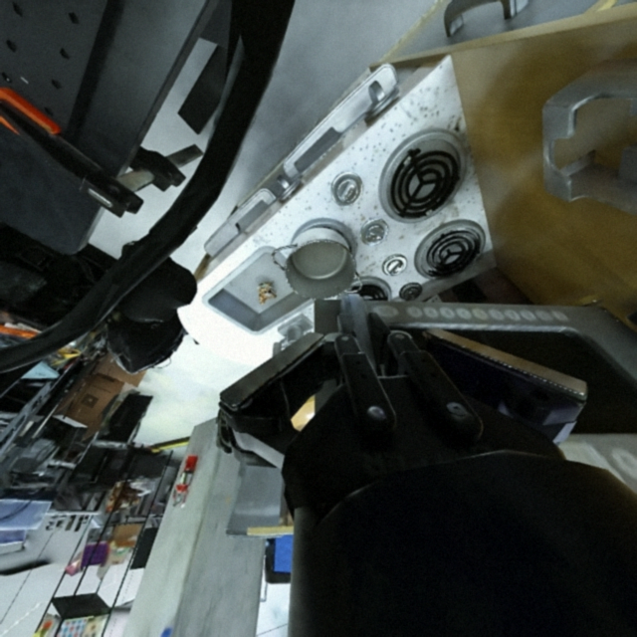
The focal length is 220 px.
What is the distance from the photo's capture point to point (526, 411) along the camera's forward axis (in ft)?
0.258

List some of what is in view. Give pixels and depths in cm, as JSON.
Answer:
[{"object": "stove knob", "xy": [347, 184], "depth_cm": 36.1}, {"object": "silver pot", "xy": [328, 260], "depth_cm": 45.3}]

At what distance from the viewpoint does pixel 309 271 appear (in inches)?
18.52

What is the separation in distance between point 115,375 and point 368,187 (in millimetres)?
1651

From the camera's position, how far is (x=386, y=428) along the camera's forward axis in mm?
65

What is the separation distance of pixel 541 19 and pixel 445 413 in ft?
1.116

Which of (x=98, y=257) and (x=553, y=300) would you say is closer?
(x=553, y=300)

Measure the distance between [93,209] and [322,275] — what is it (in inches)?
13.82

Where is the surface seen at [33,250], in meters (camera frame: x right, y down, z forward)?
(-1.164, -0.278, 0.911)

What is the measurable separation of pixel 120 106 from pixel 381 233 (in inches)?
14.62

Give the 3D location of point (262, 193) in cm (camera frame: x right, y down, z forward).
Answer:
(-12.5, -27.8, 49.7)

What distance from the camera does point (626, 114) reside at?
0.140 m

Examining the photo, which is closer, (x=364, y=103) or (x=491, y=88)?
(x=491, y=88)

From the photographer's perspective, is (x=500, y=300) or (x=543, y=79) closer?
(x=543, y=79)

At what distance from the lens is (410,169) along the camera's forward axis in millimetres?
341

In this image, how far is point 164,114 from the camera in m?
0.722

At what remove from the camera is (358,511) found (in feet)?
0.121

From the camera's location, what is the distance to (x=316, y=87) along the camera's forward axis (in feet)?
2.239
